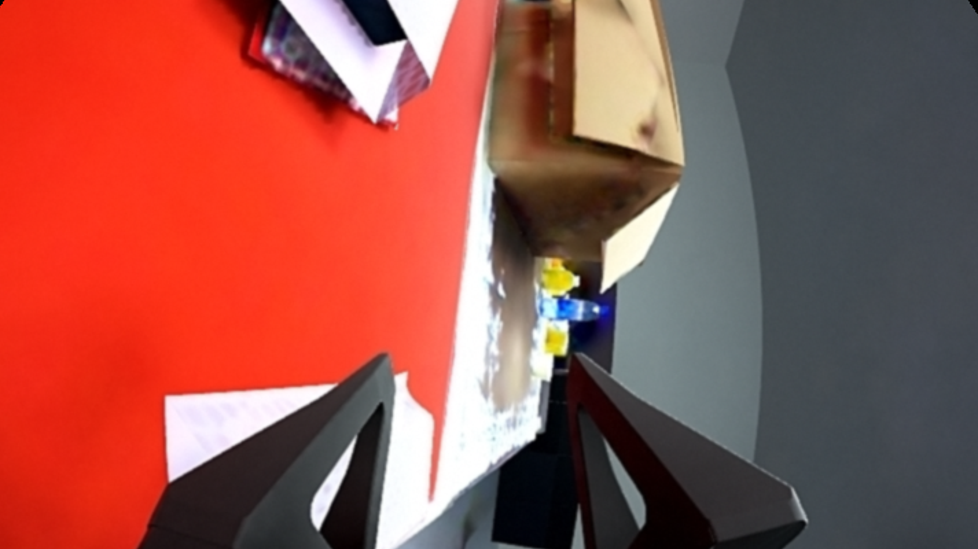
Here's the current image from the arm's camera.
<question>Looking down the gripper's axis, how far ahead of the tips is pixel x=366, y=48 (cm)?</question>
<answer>15.7 cm</answer>
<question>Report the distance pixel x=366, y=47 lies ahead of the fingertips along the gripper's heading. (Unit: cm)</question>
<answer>15.7 cm</answer>
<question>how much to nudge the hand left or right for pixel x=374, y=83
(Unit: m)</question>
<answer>left: 0.064 m</answer>
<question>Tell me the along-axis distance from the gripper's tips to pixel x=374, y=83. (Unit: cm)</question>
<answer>16.0 cm</answer>
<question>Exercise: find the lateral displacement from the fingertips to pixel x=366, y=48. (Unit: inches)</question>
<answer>left: 2.7 in</answer>
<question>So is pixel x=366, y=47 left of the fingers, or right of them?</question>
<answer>left</answer>
